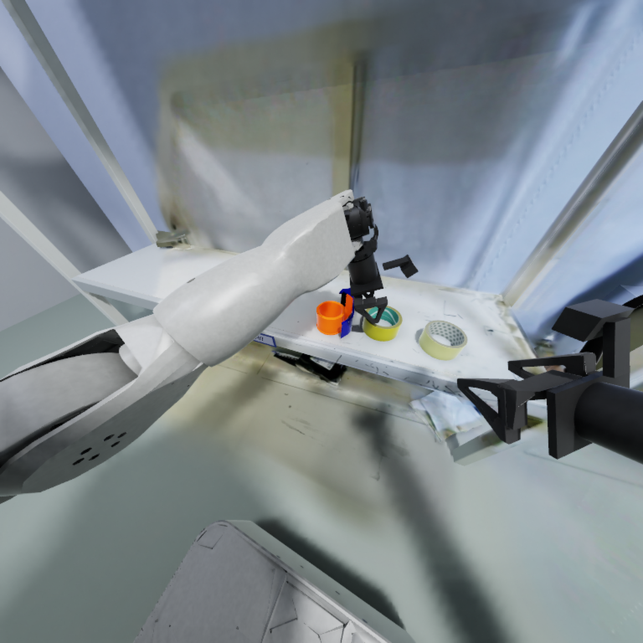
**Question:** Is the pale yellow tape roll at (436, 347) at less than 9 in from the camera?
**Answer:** No

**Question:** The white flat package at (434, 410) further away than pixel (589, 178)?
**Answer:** Yes

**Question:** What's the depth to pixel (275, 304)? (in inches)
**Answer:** Pixel (275, 304) sits about 9.7 in away.

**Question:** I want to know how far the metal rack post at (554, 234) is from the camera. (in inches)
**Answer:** Estimated at 18.7 in.

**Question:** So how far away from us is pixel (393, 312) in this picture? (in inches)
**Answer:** About 20.2 in.

